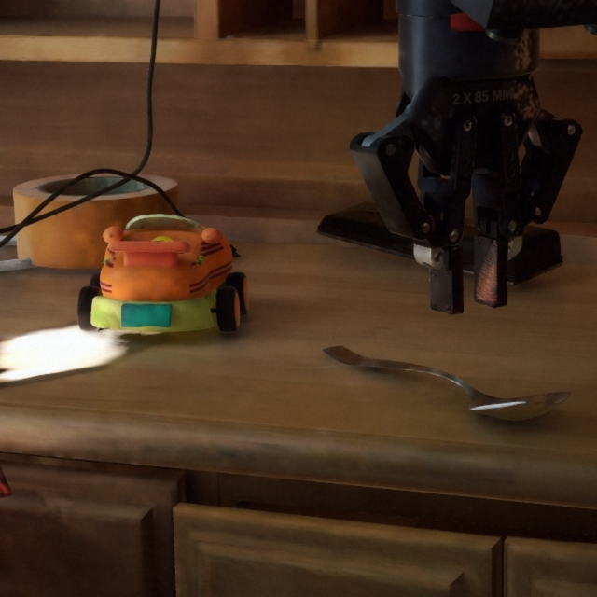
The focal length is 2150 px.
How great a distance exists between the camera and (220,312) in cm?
128.6

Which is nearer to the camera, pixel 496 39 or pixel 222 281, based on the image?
pixel 496 39

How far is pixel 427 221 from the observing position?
43.60 inches

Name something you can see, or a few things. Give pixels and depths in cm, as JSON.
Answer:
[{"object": "orange toy car", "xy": [161, 259], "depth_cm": 126.6}, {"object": "black keyboard cable", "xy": [30, 219], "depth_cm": 136.3}, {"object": "steel spoon", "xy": [485, 401], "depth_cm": 112.2}]

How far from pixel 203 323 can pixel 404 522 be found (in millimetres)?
236

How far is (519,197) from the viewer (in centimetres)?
115.7

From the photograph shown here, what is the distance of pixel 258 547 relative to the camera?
1.095 meters

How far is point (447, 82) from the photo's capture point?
1099mm

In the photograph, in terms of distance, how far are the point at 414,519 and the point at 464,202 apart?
0.381 m

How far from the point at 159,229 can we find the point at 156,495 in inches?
9.64

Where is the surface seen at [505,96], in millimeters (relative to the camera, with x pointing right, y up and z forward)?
(108, 106, 1122)

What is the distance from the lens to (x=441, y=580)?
1.059m

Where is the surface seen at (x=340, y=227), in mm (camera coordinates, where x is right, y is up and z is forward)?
(29, 50, 1517)

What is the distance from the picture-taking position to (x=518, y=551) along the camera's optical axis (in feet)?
3.431

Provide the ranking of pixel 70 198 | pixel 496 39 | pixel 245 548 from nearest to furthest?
1. pixel 496 39
2. pixel 245 548
3. pixel 70 198

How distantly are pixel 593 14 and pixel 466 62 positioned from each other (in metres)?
0.076

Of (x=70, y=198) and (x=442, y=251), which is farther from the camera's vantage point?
(x=70, y=198)

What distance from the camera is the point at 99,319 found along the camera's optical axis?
1279 mm
